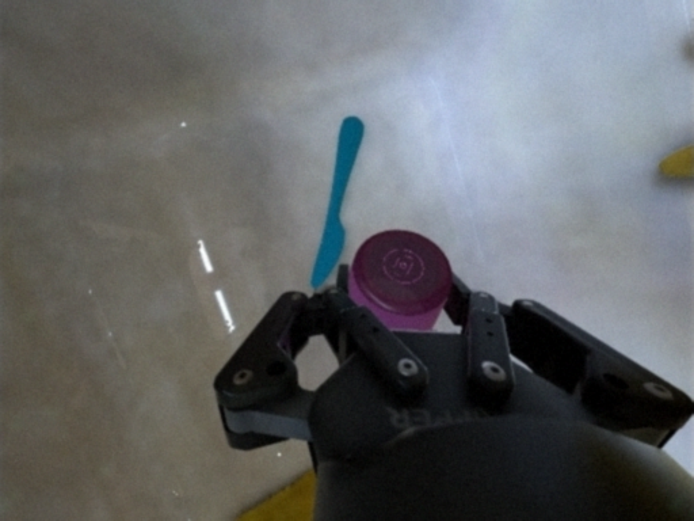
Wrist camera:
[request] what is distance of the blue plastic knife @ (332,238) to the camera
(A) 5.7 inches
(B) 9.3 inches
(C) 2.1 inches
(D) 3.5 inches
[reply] B
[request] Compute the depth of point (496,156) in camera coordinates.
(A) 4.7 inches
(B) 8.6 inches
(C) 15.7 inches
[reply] B
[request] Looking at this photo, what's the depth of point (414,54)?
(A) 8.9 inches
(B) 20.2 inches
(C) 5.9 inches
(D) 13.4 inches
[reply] A
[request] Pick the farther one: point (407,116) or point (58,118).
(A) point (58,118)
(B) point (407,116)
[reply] B
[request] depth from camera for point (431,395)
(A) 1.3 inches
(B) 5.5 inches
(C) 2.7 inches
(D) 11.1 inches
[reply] C
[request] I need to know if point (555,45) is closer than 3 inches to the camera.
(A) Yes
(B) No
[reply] B
